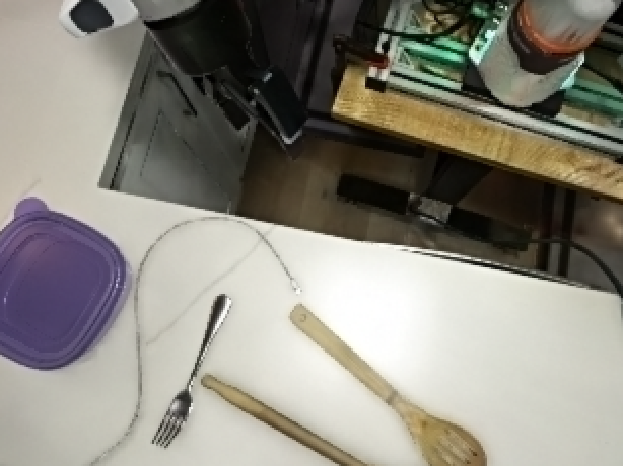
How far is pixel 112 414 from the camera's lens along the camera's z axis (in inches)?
23.07

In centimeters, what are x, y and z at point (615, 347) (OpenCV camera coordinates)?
(38.9, 14.7, 56.7)

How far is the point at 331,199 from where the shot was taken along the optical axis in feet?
5.171

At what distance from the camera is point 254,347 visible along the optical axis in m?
0.593

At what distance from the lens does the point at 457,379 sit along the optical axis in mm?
570

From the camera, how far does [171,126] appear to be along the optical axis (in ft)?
2.931

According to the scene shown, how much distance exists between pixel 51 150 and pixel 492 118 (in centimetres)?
70.8

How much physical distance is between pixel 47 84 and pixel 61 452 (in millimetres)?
494

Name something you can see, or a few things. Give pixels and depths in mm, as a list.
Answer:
- silver fork (177, 408): 579 mm
- purple lid (49, 254): 581 mm

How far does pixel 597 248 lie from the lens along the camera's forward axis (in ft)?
4.872

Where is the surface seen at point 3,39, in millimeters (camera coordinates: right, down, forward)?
(-439, -277, 706)

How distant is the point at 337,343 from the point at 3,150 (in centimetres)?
52.7

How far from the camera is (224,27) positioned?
36.7cm

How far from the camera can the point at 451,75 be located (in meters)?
0.862
